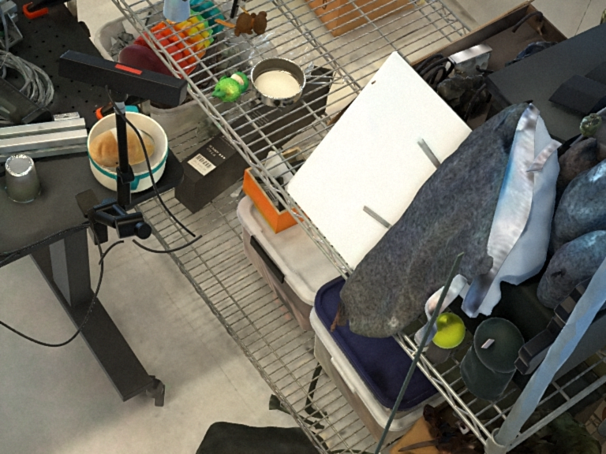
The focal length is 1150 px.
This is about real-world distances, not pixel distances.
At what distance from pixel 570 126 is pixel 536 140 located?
4.66 inches

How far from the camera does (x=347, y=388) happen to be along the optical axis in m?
2.31

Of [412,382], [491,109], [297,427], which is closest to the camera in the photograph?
[491,109]

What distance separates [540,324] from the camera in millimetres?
1619

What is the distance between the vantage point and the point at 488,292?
1610 mm

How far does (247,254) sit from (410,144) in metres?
0.81

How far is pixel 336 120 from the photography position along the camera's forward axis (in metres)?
1.98

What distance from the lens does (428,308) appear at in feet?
5.48

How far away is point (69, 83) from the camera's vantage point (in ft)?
6.33

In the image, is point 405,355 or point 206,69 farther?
point 405,355

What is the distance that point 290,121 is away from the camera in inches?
104.93

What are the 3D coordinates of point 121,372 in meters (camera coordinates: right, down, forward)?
(-0.375, 0.301, 2.380)

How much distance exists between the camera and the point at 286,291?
7.846ft

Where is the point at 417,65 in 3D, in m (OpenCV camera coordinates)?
(0.185, -0.260, 1.849)

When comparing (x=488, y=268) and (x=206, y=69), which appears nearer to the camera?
(x=488, y=268)

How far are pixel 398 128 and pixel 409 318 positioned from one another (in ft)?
0.97

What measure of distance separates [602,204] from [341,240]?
17.91 inches
